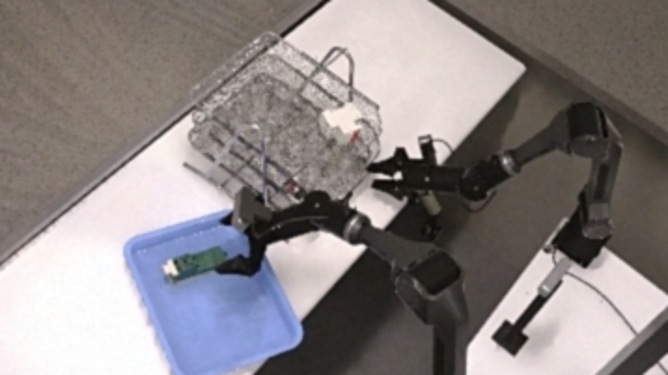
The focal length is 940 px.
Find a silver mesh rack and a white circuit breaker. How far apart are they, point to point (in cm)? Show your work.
Silver mesh rack: pixel (262, 172), depth ≈ 180.0 cm
White circuit breaker: pixel (351, 125), depth ≈ 187.2 cm
Gap across the image ≈ 19.6 cm
Depth gap = 187.2 - 180.0 = 7.2 cm
Distance = √(gap across the image² + depth gap²) = √(19.6² + 7.2²) = 20.9 cm
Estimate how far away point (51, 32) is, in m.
1.965
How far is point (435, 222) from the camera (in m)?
2.941
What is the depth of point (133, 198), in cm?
188.4
